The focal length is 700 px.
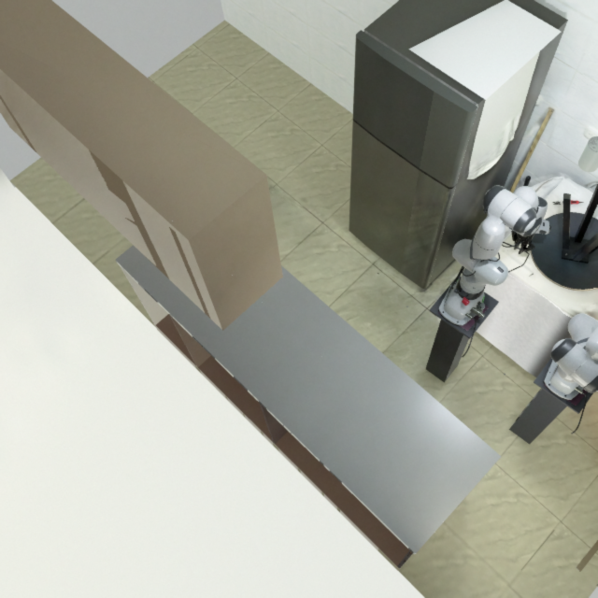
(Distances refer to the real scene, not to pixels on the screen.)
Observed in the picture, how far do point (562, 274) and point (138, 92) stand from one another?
2.12 meters

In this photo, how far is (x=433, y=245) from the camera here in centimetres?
368.6

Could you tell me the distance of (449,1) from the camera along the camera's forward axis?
2.98m

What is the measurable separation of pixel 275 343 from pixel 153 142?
1321 millimetres

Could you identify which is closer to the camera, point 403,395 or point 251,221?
point 251,221

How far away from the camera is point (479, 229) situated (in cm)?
273.7

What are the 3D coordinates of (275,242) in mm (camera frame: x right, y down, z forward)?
(-82, -195, 2413)

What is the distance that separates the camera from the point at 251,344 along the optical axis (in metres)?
3.23

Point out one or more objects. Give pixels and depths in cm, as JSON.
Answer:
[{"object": "freezer door", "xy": [431, 142], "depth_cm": 303.8}, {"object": "fridge door", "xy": [391, 226], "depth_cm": 386.7}, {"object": "wooden stick", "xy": [531, 152], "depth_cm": 353.7}]

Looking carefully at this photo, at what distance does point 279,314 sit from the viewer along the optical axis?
10.793 feet

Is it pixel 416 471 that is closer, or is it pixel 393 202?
pixel 416 471

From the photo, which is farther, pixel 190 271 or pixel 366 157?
pixel 366 157

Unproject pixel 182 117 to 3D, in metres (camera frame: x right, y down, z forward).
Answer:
(-0.365, -0.570, 2.188)

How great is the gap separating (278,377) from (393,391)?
0.52 meters

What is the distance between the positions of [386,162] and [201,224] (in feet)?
5.40

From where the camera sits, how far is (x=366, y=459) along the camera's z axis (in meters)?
2.97

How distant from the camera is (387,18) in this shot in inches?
116.48

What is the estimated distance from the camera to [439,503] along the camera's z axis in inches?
113.21
